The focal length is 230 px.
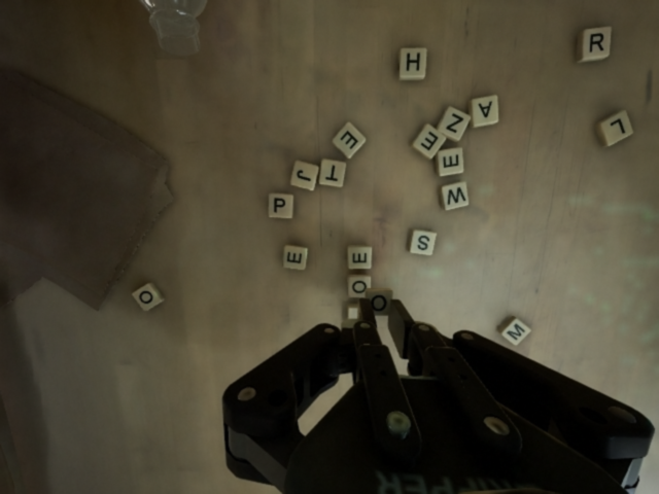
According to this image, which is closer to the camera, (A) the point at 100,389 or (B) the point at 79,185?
(B) the point at 79,185

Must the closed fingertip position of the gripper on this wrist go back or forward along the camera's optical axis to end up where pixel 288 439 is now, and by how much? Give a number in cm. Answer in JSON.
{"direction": "back", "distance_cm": 9.5}

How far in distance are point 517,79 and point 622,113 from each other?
0.258 feet

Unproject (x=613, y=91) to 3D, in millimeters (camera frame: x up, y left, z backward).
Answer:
(114, -208, -172)

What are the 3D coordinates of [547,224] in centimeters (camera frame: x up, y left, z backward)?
(1.8, -17.5, -18.9)

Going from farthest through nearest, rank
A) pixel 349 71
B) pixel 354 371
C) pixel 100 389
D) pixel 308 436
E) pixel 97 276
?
1. pixel 100 389
2. pixel 97 276
3. pixel 349 71
4. pixel 354 371
5. pixel 308 436

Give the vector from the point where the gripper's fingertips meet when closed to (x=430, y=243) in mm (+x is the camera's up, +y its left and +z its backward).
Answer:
(48, -47, -23)

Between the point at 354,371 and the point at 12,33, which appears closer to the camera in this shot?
the point at 354,371

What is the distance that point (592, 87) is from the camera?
0.172 m

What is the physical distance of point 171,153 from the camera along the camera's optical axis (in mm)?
186

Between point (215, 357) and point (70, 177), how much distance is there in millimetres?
189

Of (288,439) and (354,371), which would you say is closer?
(288,439)

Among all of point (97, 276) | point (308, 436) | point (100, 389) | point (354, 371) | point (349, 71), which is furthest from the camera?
point (100, 389)

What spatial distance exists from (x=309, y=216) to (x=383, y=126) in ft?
0.294

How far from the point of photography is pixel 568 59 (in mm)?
169

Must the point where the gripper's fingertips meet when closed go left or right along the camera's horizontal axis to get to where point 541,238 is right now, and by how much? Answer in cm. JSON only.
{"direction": "right", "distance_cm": 13.8}

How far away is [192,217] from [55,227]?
0.114 meters

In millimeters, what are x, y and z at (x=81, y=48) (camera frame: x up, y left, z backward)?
(147, 184, -175)

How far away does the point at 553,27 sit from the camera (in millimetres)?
166

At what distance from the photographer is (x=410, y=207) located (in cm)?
18.9

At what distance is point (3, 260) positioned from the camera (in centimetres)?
20.1

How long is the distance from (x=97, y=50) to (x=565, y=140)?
358 millimetres

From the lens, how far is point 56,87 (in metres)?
0.179

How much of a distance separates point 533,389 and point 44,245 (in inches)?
13.31

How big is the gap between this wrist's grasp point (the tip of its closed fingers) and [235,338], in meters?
0.132

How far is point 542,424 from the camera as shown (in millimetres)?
90

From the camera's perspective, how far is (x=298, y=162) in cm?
18.0
